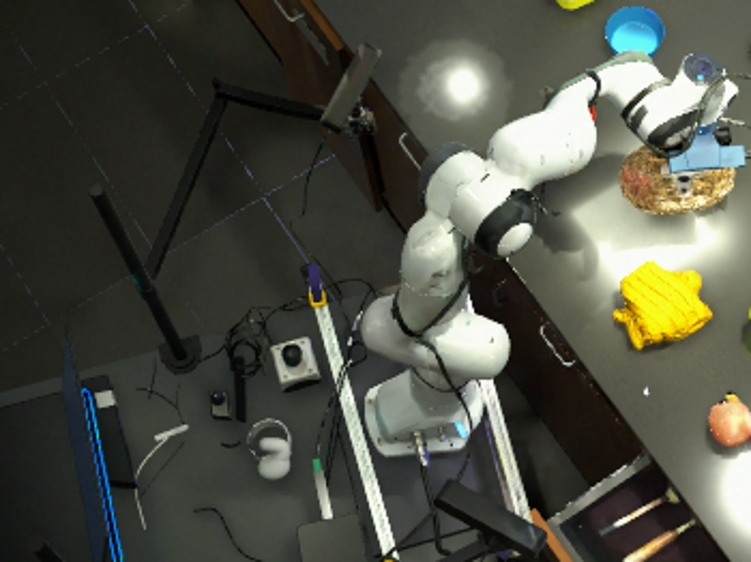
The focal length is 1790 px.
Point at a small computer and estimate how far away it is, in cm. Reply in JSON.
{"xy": [342, 537], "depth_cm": 324.4}
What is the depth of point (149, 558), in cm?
327.3
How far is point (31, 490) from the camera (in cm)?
324.1
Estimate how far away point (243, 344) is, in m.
3.443
